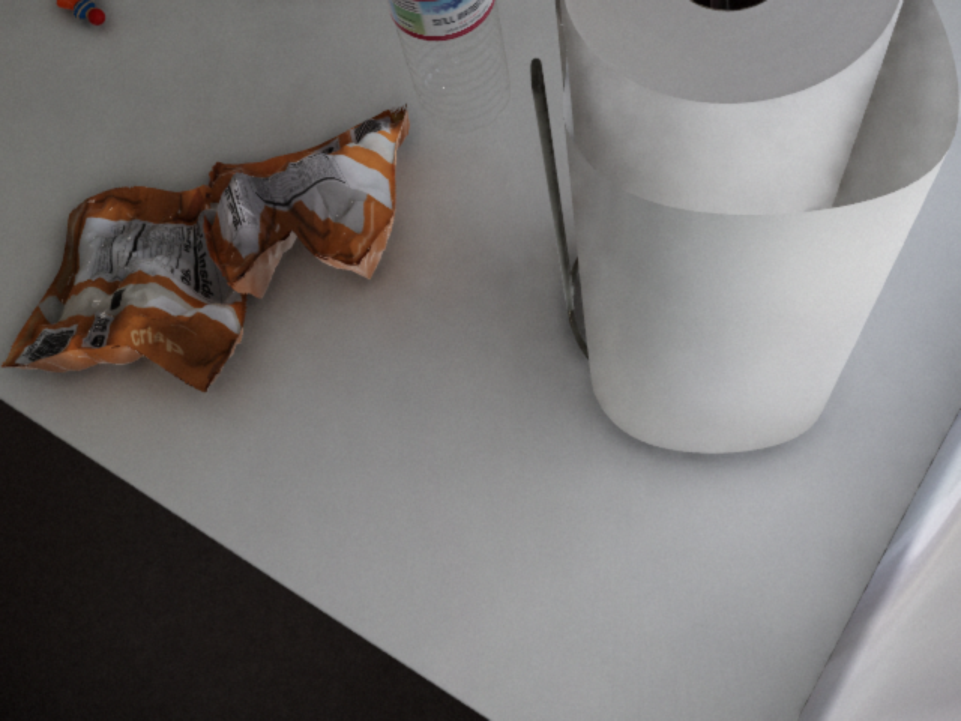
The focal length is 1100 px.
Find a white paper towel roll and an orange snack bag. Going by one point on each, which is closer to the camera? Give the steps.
White paper towel roll: at (736, 331), depth ≈ 44.7 cm
Orange snack bag: at (346, 188), depth ≈ 64.8 cm
Comparison: 44.7 < 64.8
Closer to the camera: white paper towel roll
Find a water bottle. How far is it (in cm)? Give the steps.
Position in the image: (458, 59)
Edge pixels: (408, 70), (505, 53)
Span in pixels = sqrt((505 - 408)^2 + (70 - 53)^2) = 98 px
Real span ≈ 6.1 cm
Depth = focal length * real span / span in pixels = 1100 * 6.1 / 98 = 68.5 cm
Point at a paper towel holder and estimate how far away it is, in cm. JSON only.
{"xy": [541, 114], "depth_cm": 46.4}
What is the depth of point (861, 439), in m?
0.614
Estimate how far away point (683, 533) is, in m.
0.607
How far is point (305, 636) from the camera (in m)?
1.363
